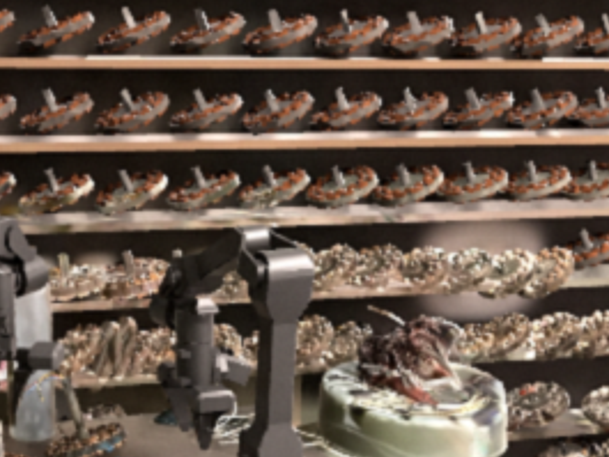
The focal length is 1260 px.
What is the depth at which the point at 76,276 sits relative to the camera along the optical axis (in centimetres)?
218.7

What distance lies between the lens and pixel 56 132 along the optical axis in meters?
2.216

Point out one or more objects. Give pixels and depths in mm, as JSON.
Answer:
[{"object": "pale green cylinder", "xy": [368, 416], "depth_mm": 2055}]

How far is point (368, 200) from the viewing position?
2483mm

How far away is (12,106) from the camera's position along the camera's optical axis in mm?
2077

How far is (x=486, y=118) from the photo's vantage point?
2.389 metres

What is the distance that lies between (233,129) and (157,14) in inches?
10.89

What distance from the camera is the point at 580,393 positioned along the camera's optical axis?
2.747 meters

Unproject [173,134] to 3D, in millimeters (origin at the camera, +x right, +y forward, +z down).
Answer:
(-241, 2301, -172)

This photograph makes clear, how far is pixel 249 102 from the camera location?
2.347 metres

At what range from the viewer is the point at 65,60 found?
2.068 m

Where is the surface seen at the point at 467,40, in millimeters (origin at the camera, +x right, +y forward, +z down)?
(294, 2398, -346)
